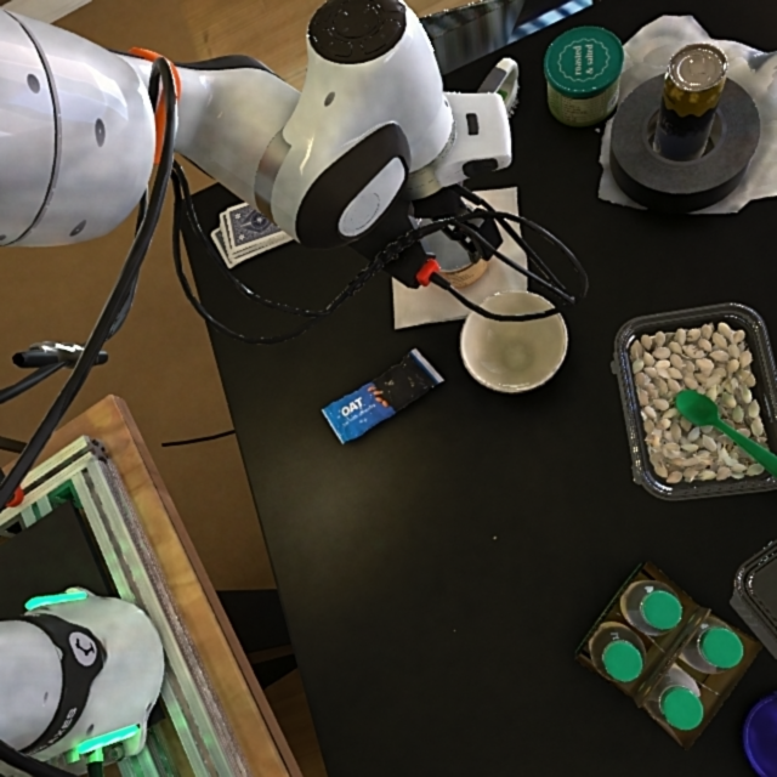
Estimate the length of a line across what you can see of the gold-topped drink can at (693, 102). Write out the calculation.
Physical span ≈ 5.7 cm
Opposite edges: (661, 93), (716, 109)
Span in pixels = √((716 - 661)² + (109 - 93)²) = 57 px
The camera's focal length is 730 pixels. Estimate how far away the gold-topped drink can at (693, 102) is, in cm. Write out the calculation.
Distance = focal length × physical span / span in pixels = 730 × 5.7 / 57 = 73.0 cm
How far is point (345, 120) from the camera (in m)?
0.510
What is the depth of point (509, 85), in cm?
90.3
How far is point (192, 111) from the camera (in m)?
0.537
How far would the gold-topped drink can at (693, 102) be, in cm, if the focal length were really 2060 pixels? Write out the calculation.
Distance = focal length × physical span / span in pixels = 2060 × 5.7 / 57 = 206.0 cm
